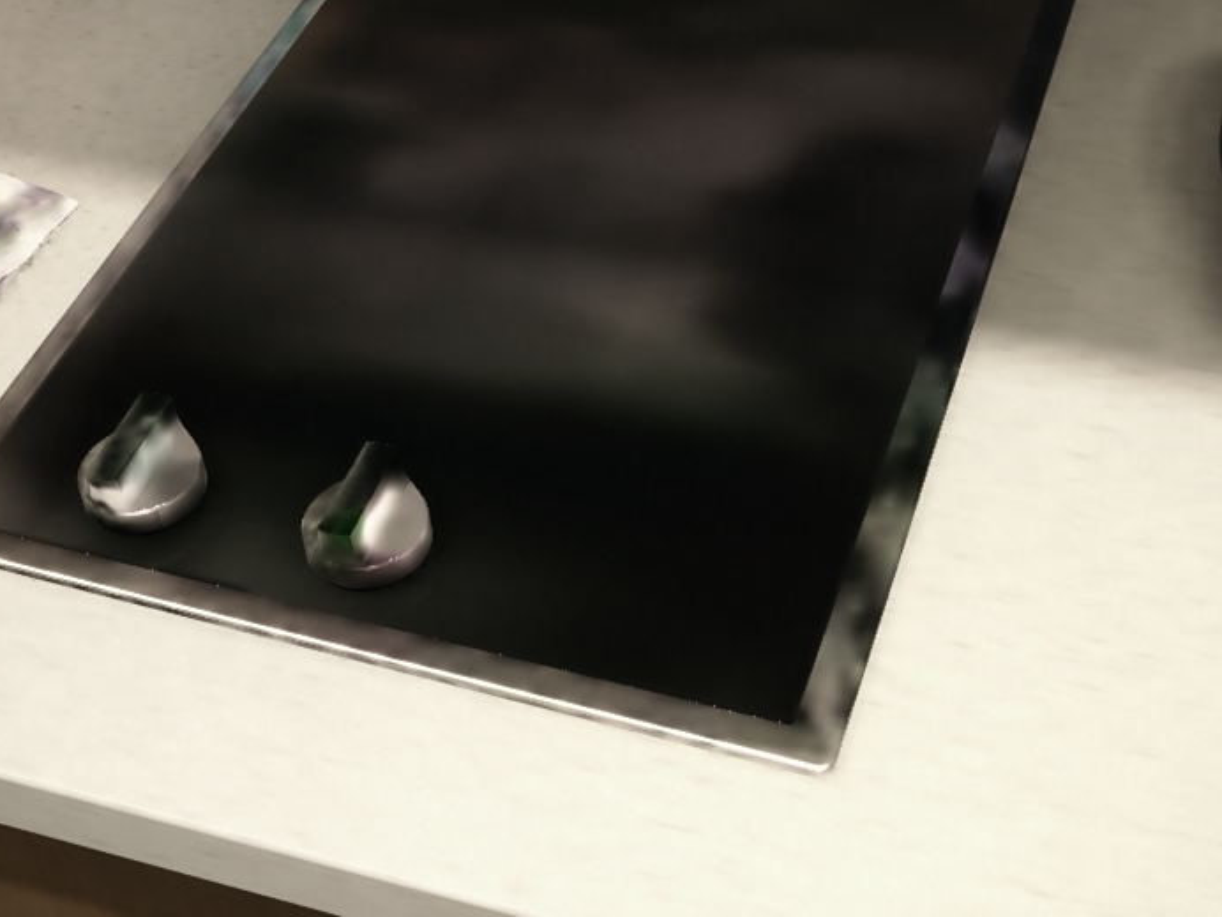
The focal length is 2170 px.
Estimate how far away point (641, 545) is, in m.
0.675
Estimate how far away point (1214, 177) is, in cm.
79.6
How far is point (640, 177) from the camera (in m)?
0.803
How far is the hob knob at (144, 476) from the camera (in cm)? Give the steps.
Physical span ≈ 4.0 cm
Edges: (101, 526), (185, 431)
Apparent span = sqrt((185 - 101)^2 + (526 - 431)^2) = 127 px
Distance = focal length * physical span / apparent span = 2170 * 4.0 / 127 = 68.3 cm
